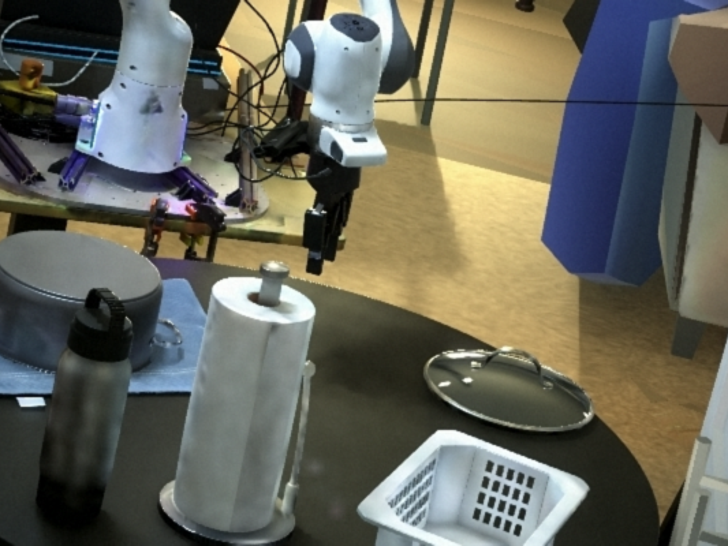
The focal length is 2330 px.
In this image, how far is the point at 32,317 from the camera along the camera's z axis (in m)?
3.059

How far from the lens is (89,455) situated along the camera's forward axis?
8.844 ft

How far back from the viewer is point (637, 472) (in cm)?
320.8

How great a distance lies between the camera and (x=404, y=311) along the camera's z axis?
11.665 feet

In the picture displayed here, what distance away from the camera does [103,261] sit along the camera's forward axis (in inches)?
125.21

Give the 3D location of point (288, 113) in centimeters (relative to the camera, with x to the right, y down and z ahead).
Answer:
(-12.8, -27.2, 397.5)

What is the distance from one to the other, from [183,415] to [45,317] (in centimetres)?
22.2

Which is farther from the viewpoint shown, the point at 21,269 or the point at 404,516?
the point at 21,269

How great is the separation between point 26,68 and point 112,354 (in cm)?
125.9

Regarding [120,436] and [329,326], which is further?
[329,326]

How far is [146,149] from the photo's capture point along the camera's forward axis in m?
3.655

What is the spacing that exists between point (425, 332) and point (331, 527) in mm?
686

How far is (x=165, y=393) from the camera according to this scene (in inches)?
122.32

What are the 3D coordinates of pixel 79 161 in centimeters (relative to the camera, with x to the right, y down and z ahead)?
(-44.8, -17.6, 367.3)

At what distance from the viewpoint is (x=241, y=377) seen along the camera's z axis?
8.812 feet

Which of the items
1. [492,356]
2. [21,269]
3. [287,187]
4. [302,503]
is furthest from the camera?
[287,187]

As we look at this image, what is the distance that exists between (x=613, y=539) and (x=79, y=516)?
713 mm
